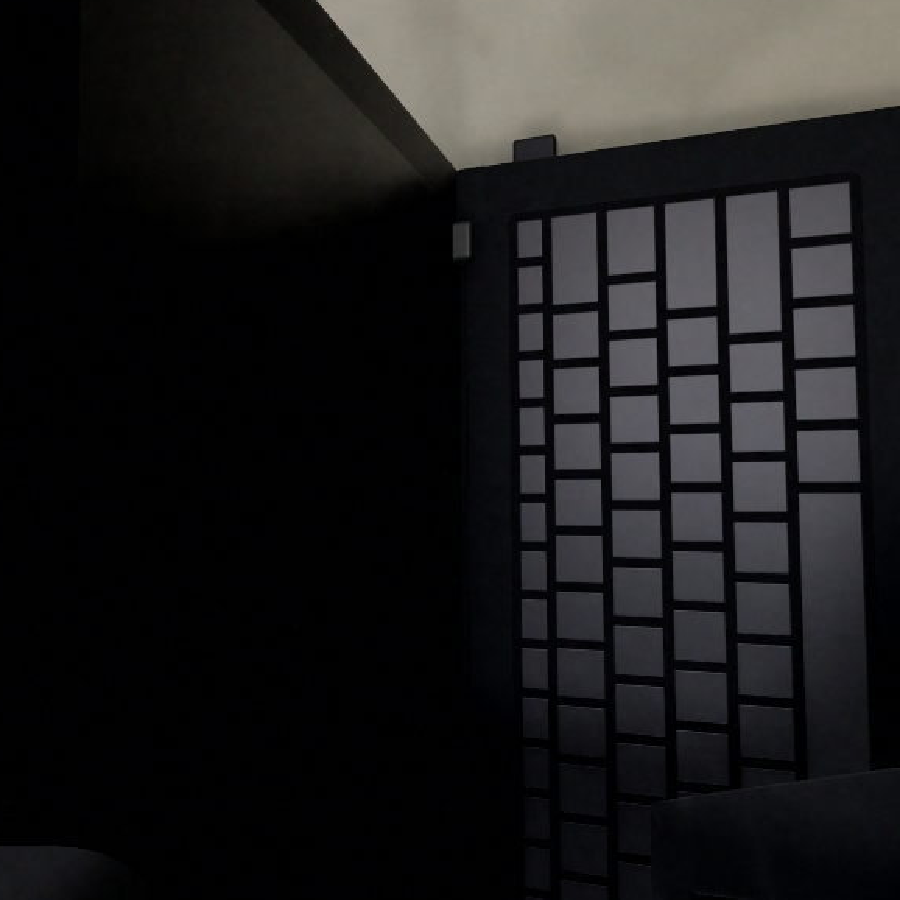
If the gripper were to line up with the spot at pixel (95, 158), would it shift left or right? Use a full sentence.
In this image, the spot at pixel (95, 158) sits on the gripper's left.
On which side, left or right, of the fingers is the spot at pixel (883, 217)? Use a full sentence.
To reach the spot at pixel (883, 217), the hand has to go right.
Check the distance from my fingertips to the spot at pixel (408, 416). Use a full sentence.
The Euclidean distance from the gripper fingertips to the spot at pixel (408, 416) is 14.8cm.
